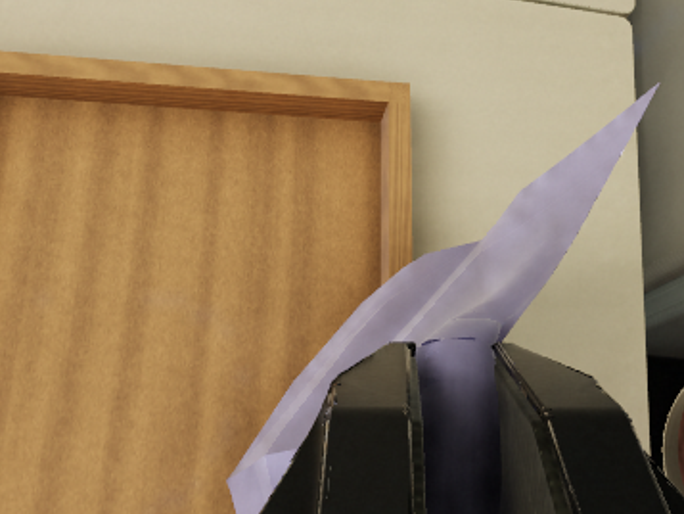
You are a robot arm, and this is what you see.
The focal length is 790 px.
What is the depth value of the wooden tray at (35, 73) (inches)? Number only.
11
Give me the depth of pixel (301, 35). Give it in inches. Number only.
12
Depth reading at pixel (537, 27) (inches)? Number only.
13
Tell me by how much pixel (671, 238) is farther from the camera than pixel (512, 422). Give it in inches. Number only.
9
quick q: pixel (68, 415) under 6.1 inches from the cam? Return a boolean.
False
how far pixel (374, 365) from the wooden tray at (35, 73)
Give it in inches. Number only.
9
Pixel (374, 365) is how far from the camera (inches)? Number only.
3
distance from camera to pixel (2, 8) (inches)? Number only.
12
